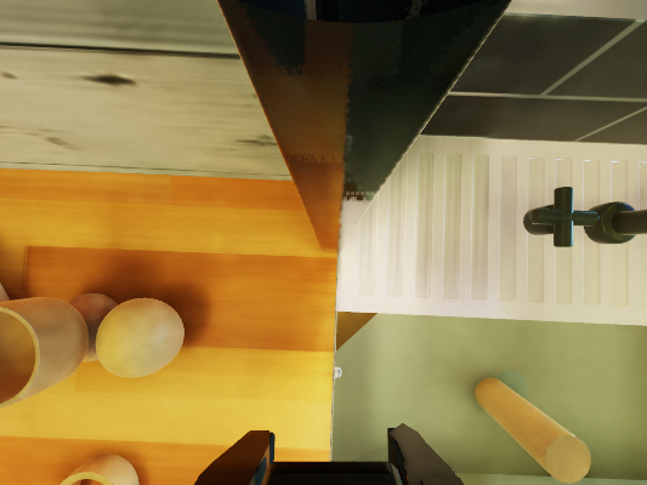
- distance camera the tall wooden cylinder at <562, 450>
Answer in a sentence.
- The tall wooden cylinder at <562, 450> lies at roughly 0.184 m from the camera.
- Pixel <106, 338> — depth? Answer in a sentence.
- Pixel <106, 338> has a depth from the camera of 0.149 m.
- From the camera, how far is the wooden ball at <142, 346>? Answer in a sentence.
- From the lens, the wooden ball at <142, 346> is about 0.150 m away.
- Given pixel <205, 461> and pixel <115, 359>, return the one closer to the camera. Answer in a sentence.
- In the comparison between pixel <205, 461> and pixel <115, 359>, the closer to the camera is pixel <115, 359>.
